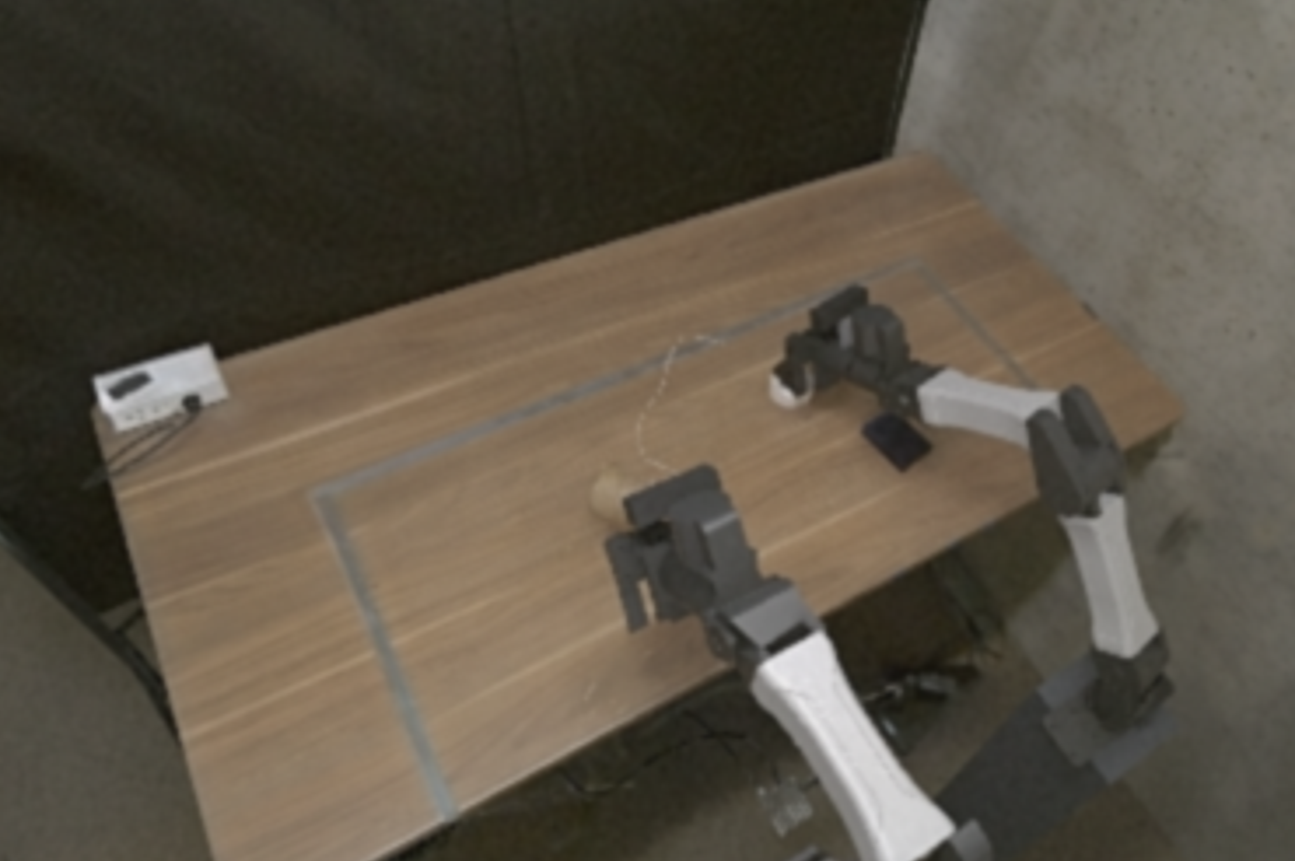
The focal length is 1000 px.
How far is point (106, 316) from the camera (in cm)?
127.6
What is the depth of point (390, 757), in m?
1.115
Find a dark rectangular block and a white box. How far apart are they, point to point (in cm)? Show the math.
Dark rectangular block: pixel (897, 442), depth ≈ 150.0 cm
White box: pixel (176, 386), depth ≈ 131.8 cm
Gap in the image plane ≈ 97.8 cm
Depth gap = 150.0 − 131.8 = 18.2 cm
Distance = √(gap in the image plane² + depth gap²) = √(97.8² + 18.2²) = 99.5 cm
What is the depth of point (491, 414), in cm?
143.1
